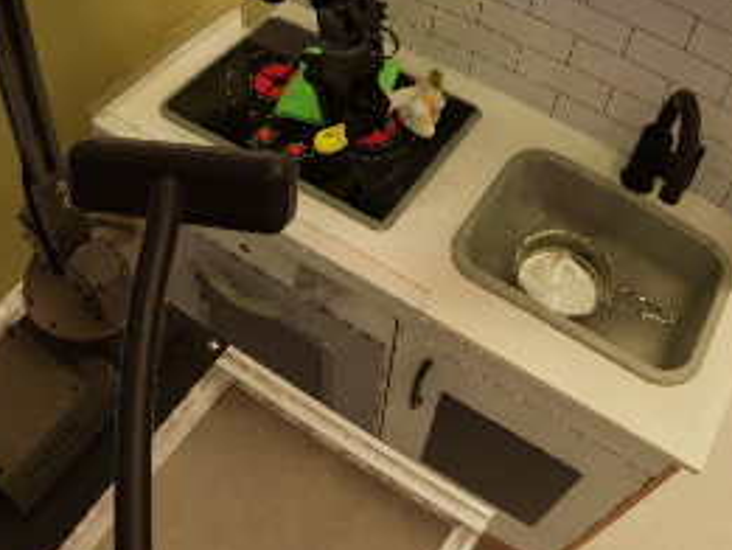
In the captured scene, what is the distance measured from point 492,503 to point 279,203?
0.68 metres

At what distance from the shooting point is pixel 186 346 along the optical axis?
575 mm

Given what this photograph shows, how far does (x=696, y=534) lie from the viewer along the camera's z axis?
3.793ft

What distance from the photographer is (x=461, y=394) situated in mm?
684

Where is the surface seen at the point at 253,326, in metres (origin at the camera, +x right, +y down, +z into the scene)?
(-0.134, 0.062, 0.868)

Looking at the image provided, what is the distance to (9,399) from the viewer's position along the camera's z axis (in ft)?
1.55

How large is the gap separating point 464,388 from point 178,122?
15.01 inches

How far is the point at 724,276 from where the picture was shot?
625 millimetres

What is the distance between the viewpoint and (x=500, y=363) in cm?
60.3

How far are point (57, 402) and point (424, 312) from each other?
0.30m

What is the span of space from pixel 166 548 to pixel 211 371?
0.67 metres

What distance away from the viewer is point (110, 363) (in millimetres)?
517

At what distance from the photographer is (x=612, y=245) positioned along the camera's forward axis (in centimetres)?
71.4

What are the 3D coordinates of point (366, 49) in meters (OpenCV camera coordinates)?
(0.000, -0.181, 0.569)

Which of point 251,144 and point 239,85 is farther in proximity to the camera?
point 239,85
